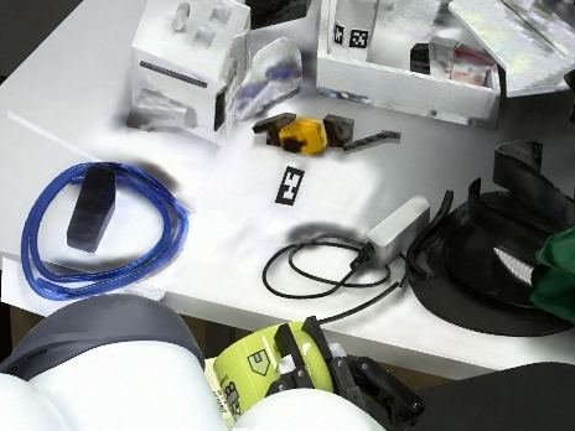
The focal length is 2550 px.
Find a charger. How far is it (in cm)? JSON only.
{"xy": [400, 224], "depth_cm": 235.5}
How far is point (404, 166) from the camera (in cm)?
249.1
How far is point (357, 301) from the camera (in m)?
2.301
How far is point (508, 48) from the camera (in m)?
2.560
